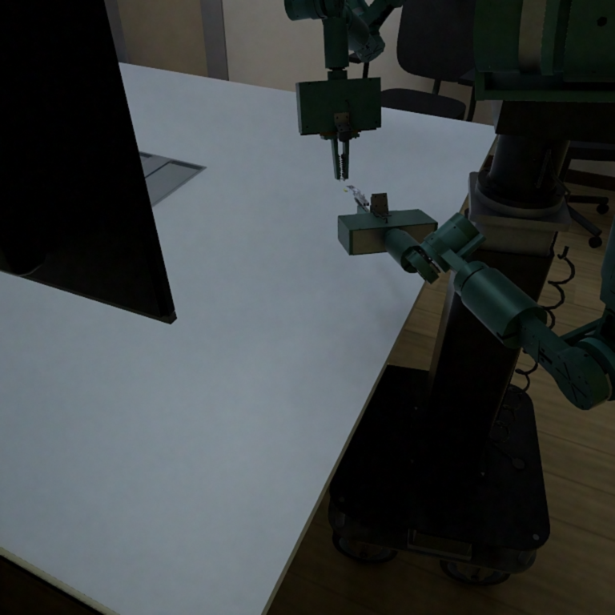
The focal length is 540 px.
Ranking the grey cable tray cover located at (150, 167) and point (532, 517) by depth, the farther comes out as the grey cable tray cover located at (150, 167).
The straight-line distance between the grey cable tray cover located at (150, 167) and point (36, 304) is 638 millimeters.
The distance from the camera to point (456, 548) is 1176 millimeters.
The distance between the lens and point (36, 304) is 1122 millimeters.
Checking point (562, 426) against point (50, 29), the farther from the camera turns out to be point (562, 426).
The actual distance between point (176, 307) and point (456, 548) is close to 796 millimeters.
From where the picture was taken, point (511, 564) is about 1190 millimeters away.
